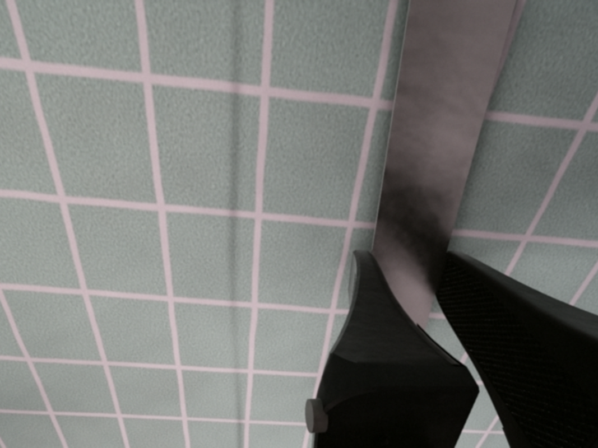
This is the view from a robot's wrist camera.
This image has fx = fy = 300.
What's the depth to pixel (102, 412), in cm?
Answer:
Estimated at 17.8 centimetres.
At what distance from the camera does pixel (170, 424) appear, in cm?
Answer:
It's about 18.5 centimetres away.
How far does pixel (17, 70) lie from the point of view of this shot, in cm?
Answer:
Roughly 9.8 centimetres.
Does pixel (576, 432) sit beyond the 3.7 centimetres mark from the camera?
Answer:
Yes
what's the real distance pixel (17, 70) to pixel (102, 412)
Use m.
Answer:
Just about 0.185 metres.
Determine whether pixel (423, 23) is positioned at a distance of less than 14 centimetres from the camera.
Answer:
Yes
